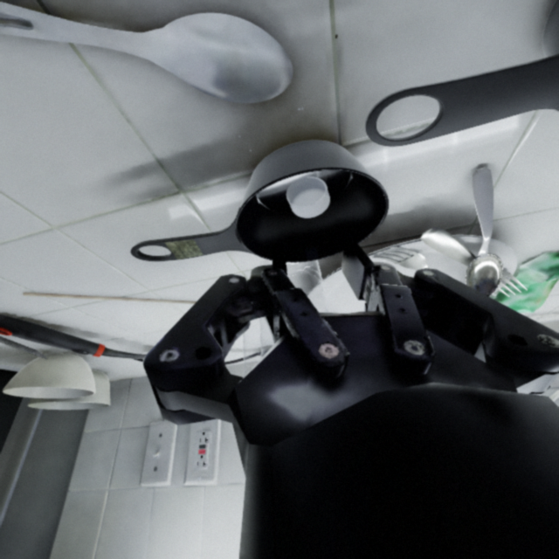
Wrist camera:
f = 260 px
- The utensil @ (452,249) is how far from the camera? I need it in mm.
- 219 millimetres
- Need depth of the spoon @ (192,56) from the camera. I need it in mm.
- 117 millimetres
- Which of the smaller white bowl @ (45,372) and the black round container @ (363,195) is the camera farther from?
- the smaller white bowl
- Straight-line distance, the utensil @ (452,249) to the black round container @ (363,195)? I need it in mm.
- 103 millimetres
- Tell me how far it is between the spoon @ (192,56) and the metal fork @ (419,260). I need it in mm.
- 223 millimetres
